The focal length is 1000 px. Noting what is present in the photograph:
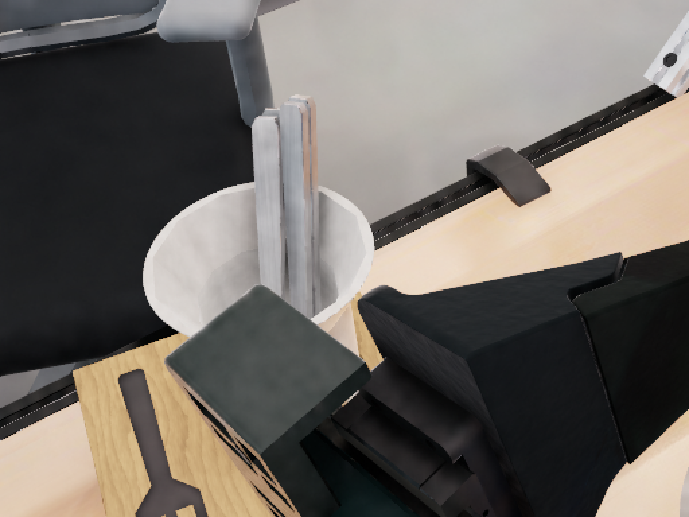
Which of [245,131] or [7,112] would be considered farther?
[7,112]

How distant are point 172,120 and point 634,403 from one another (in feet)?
3.705

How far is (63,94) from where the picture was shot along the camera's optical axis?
131.3 centimetres

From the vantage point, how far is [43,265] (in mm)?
1079

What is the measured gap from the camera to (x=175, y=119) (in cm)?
124.6

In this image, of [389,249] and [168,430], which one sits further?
[389,249]

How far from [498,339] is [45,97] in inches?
49.66

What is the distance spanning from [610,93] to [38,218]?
1.269m

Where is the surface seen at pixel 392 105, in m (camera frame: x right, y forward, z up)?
(0.098, 2.058, 0.314)

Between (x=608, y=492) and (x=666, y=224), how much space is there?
0.174 meters

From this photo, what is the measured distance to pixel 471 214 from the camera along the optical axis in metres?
0.564

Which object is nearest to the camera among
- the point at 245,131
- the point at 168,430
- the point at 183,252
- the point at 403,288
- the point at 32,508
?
the point at 183,252

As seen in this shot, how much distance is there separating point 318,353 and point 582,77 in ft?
6.548

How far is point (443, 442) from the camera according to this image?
15.1cm

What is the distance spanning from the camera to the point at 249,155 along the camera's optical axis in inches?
46.62

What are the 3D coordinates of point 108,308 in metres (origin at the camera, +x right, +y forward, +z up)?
(-0.243, 1.030, -0.052)

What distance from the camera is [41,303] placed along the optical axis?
40.89 inches

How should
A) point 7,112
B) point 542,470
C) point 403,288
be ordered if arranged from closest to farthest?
point 542,470
point 403,288
point 7,112

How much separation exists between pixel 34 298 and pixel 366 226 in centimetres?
77.2

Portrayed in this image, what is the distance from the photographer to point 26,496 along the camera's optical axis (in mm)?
463

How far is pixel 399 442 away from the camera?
0.527ft

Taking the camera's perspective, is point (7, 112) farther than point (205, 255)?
Yes

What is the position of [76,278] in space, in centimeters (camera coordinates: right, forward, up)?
(-28.4, 106.0, -2.1)
